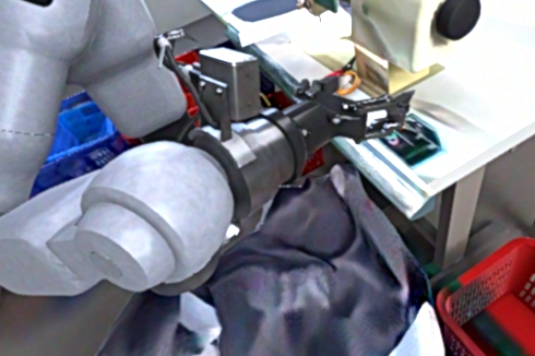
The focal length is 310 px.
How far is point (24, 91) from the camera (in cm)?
36.2
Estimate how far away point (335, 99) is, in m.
0.333
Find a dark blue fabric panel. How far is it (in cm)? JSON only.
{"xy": [280, 8], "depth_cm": 125.8}
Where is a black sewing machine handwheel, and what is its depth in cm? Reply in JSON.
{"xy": [466, 6], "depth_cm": 48.8}
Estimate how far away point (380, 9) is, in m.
0.595
